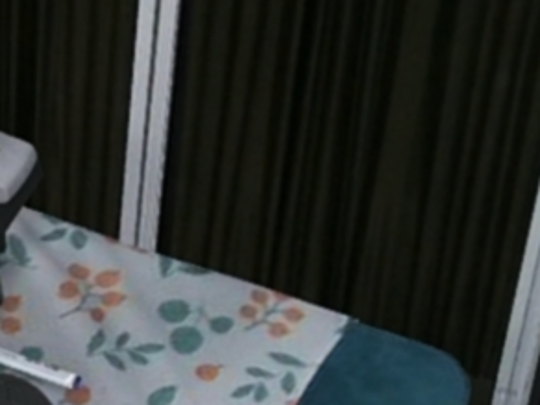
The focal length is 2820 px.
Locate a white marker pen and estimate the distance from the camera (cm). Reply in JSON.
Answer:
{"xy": [65, 376], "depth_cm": 262.9}

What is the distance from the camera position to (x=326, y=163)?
2980 millimetres

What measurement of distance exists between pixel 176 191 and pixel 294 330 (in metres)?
0.504

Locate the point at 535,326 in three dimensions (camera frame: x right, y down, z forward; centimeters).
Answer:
(26.8, 12.5, 285.1)

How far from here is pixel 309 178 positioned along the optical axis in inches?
118.69

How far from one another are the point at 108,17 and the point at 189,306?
0.467m

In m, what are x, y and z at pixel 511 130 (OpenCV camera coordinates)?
(0.236, -0.070, 2.761)

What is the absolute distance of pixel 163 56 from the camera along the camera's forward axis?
120.73 inches

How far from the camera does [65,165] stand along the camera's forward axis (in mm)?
3239

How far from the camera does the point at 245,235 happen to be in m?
3.141

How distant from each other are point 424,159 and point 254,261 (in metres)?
0.349

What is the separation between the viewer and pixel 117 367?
266.5 cm

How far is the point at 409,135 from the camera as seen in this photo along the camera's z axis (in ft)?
9.414

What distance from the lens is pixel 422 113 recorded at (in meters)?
2.837

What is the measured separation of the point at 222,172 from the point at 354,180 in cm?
20.4
